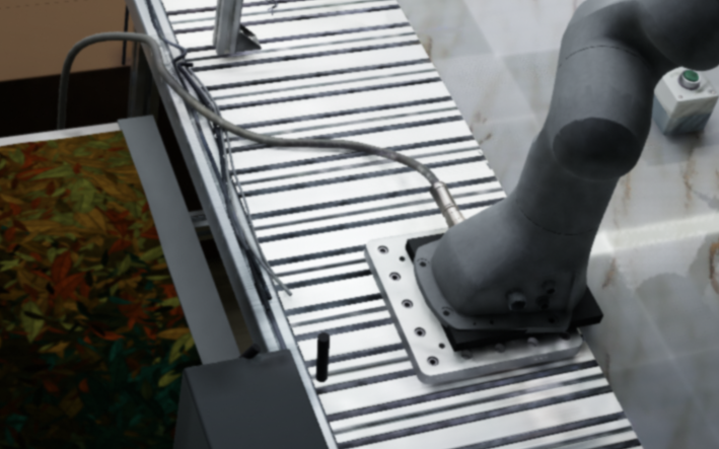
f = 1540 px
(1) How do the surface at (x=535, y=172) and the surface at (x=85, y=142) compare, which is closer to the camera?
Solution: the surface at (x=535, y=172)
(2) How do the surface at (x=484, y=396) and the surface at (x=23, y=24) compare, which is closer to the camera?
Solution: the surface at (x=484, y=396)
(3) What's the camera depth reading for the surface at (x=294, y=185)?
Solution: around 2.05 metres
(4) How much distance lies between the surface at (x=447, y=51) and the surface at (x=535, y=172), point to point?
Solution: around 0.53 metres
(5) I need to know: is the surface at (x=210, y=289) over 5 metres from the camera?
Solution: no
